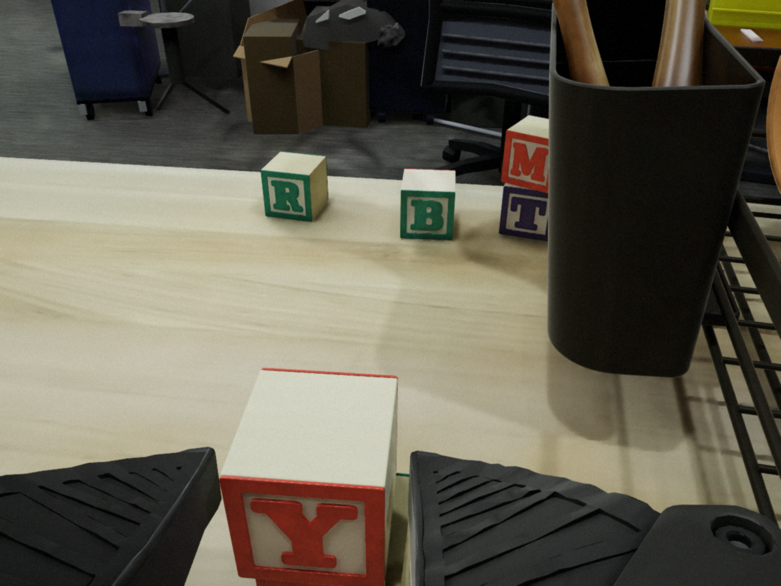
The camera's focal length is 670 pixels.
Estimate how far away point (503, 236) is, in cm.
37.6
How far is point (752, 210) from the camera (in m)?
0.405
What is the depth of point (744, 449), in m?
0.212
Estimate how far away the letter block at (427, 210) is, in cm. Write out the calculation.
Real span ≈ 4.1 cm
Edge pixels: (426, 239), (429, 169)
Apparent span = √((429 − 426)² + (239 − 169)²) = 70 px
Depth = focal length × real span / apparent span = 670 × 4.1 / 70 = 39.2 cm
